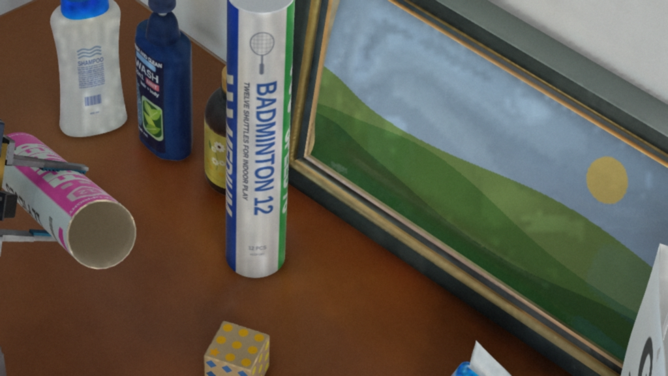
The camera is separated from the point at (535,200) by 2.02 m.
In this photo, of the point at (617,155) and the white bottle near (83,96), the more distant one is the white bottle near (83,96).
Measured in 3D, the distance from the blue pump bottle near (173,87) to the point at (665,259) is 0.69 m.
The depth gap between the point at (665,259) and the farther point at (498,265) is 0.36 m.
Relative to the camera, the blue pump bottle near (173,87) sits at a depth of 2.20 m.
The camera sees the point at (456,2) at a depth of 1.97 m.
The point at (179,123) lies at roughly 2.24 m from the camera.
